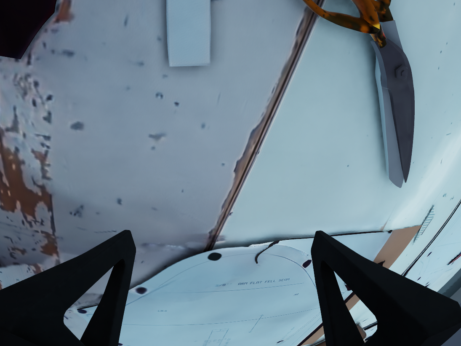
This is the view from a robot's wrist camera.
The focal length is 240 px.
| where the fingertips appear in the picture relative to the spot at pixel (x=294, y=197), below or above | below |
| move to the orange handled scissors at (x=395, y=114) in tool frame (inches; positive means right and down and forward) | [6, -2, 4] |
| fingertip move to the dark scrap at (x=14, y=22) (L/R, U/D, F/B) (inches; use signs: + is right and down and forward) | [-6, -5, 2] |
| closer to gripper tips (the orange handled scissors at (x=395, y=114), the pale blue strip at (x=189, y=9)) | pale blue strip |
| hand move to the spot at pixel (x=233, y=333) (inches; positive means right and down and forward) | [1, 14, 5] |
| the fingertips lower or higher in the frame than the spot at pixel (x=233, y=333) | higher |
